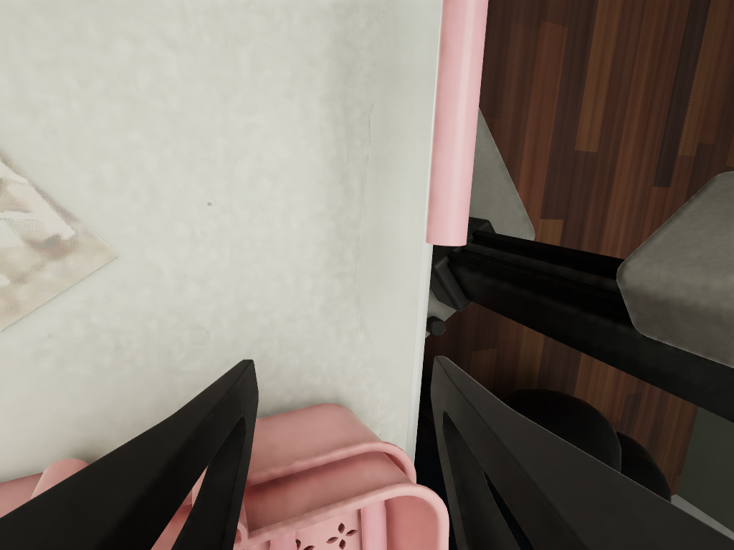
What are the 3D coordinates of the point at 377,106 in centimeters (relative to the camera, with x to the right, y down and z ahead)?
(0.7, -10.9, 26.5)

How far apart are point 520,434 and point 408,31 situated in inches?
10.42

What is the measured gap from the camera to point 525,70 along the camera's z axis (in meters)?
1.094

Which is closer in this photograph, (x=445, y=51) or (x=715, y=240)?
(x=445, y=51)

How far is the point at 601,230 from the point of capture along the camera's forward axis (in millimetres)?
1339

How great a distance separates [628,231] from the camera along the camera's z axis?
1389 mm

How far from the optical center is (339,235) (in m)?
0.275

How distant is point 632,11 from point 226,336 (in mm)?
1492

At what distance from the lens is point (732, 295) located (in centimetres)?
29.4

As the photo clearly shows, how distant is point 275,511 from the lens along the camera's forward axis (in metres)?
0.197

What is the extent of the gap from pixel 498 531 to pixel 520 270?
2.017 feet

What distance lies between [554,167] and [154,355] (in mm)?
1229

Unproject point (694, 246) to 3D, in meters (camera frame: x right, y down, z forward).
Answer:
(0.271, -0.023, 0.340)

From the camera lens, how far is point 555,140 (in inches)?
46.61

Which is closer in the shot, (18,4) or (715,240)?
(18,4)

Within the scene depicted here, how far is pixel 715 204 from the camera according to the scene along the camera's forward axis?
0.364 meters

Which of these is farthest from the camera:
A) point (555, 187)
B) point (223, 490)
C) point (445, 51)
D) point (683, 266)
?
point (555, 187)
